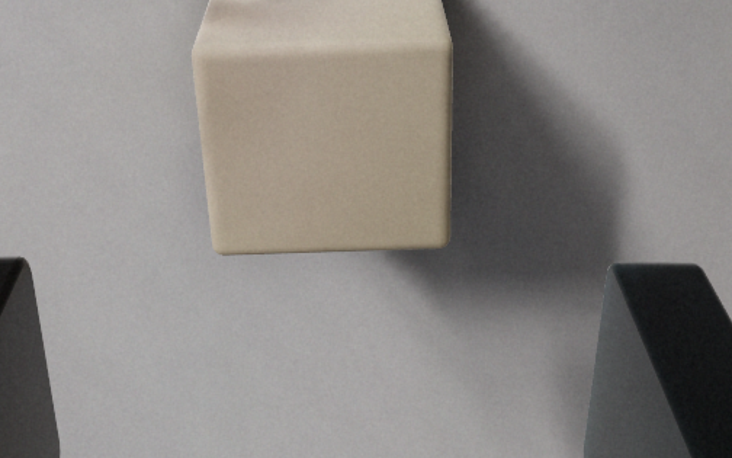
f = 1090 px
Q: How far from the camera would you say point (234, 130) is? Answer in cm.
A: Approximately 12.8 cm.
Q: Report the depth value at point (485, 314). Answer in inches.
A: 7.5 in.
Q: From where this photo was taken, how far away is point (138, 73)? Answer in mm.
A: Around 167 mm.
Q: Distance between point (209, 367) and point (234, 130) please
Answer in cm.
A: It's about 7.7 cm.
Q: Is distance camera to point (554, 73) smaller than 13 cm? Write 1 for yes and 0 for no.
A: 0
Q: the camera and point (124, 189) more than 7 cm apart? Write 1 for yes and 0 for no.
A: 1
